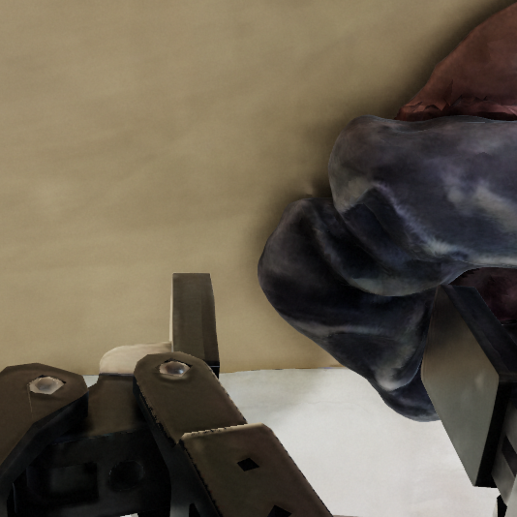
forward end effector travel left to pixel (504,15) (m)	0.011
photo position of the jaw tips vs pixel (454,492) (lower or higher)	higher
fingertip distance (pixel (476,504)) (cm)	14.9
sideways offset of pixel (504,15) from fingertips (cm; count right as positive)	+3.2
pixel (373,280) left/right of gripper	right
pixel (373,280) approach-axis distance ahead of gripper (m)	0.014
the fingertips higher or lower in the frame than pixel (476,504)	higher
